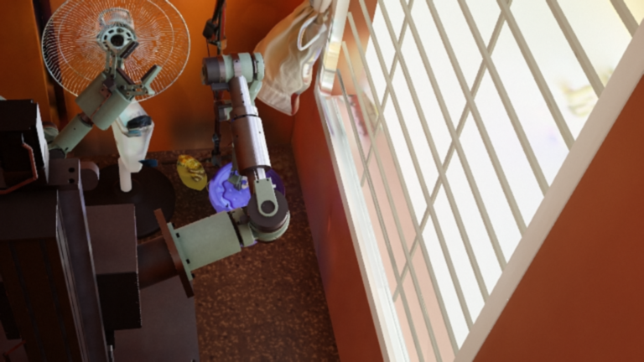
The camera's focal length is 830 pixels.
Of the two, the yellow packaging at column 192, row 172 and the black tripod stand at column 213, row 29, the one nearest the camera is the black tripod stand.
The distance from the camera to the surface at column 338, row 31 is 2.27 m.
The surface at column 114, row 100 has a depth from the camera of 1.88 m.
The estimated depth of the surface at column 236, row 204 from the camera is 2.50 m.
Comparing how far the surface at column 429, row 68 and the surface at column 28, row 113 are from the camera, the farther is the surface at column 429, row 68.
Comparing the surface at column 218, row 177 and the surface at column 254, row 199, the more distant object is the surface at column 218, row 177.
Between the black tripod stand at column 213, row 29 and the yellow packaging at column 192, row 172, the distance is 0.59 m.
